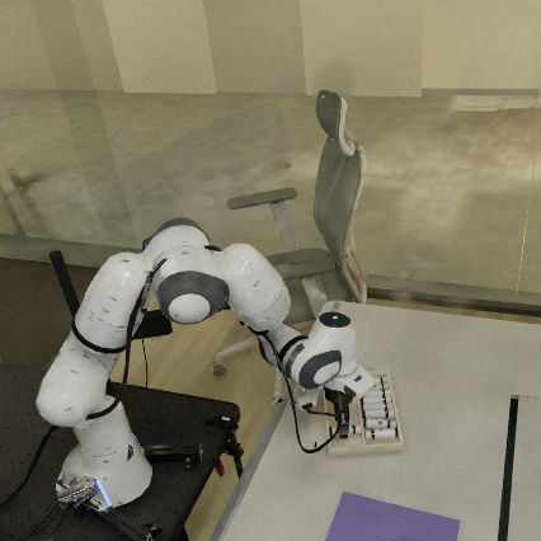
What's the distance from my viewpoint to the spot at (x=390, y=464)? 1.44 metres
Estimate depth: the spot at (x=104, y=502). 1.34 metres
From where this photo was taken, how far away is the chair at (x=339, y=188)? 2.55 metres
Please estimate how far the chair at (x=339, y=188) lies from the spot at (x=104, y=502). 1.61 metres
Between the spot at (x=446, y=407) and the spot at (x=339, y=159), how much farther out is the latter? 0.98 metres
Which lies at the greater depth: the spot at (x=334, y=193) or the spot at (x=20, y=456)? The spot at (x=334, y=193)
What's the 3D distance the spot at (x=20, y=456) to the spot at (x=334, y=193)? 1.60 metres
Please estimate how far the spot at (x=437, y=417) lies from the spot at (x=339, y=159). 1.30 metres
